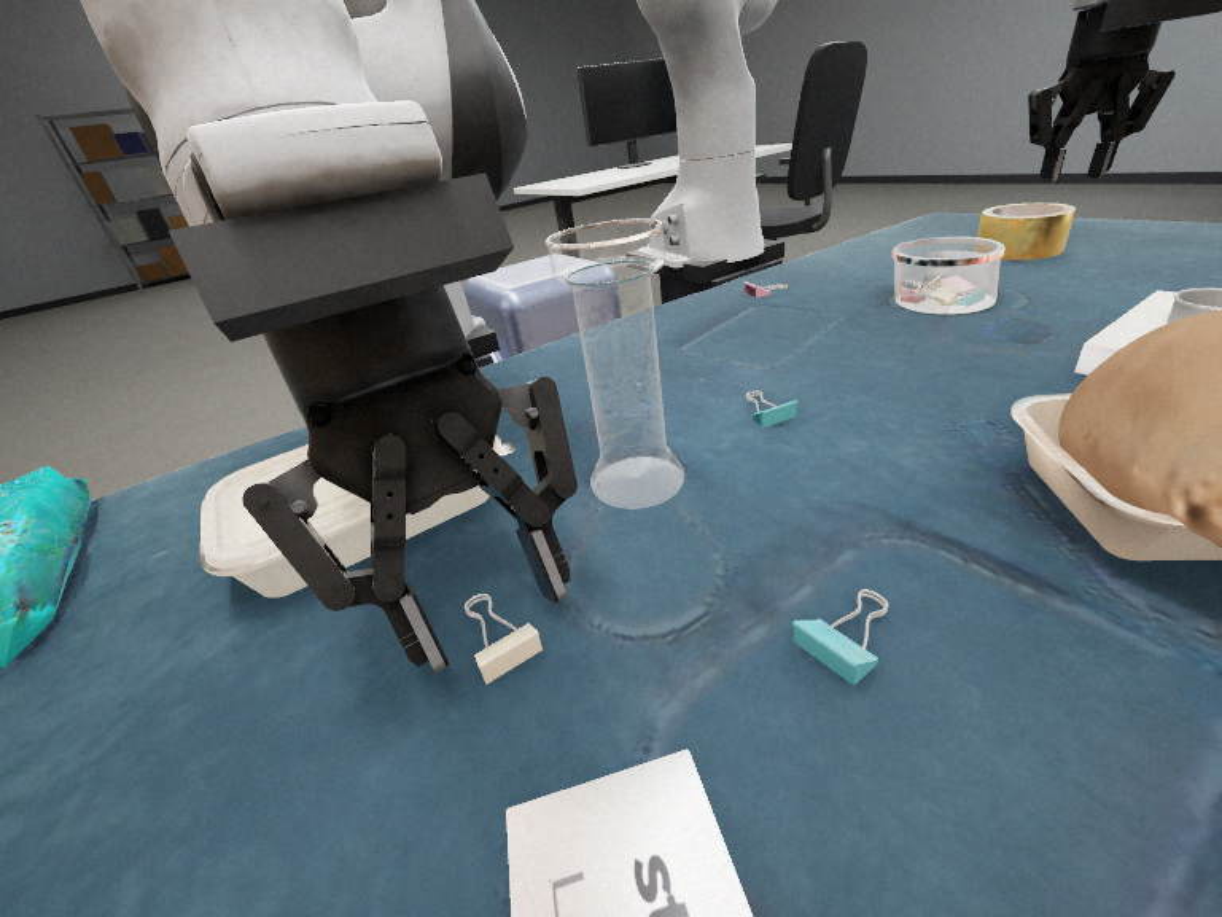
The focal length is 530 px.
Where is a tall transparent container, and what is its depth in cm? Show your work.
Location: (624, 390)
Edges: (604, 221), (626, 507)
Apparent size = √((626 − 604)² + (507 − 221)²) = 287 px
Physical size ≈ 17.6 cm
Distance = focal length × physical size ÷ apparent size = 530 × 17.6 ÷ 287 = 32.5 cm
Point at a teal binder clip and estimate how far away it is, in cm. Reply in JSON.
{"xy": [839, 648], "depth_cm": 23.0}
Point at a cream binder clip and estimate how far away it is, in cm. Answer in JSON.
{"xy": [521, 650], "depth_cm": 25.8}
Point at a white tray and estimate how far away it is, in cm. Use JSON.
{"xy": [1060, 475], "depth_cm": 29.1}
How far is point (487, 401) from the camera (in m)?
0.24
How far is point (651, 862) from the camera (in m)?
0.14
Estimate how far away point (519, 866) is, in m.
0.15
